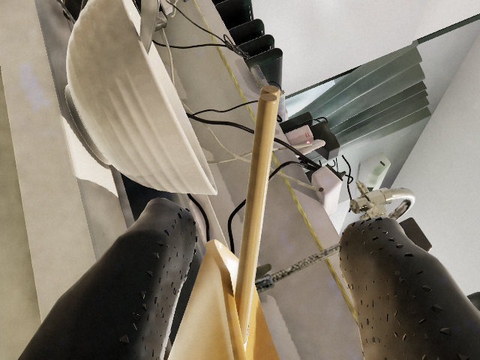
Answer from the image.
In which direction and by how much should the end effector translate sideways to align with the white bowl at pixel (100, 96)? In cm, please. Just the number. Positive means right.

-9.2

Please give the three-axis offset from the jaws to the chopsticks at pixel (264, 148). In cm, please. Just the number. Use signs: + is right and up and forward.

-0.1, 1.5, 1.1

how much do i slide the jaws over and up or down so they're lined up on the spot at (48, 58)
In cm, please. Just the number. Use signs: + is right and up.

-14.4, 0.5

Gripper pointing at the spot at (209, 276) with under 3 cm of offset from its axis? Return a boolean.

false

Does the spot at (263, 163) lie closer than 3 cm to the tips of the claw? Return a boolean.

true

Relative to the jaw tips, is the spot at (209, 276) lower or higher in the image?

lower

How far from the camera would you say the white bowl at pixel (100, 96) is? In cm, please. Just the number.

22.4

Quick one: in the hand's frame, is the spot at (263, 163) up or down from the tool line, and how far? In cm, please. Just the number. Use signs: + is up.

1.0

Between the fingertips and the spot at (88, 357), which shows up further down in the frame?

the spot at (88, 357)

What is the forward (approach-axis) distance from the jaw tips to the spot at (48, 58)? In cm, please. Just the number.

18.2

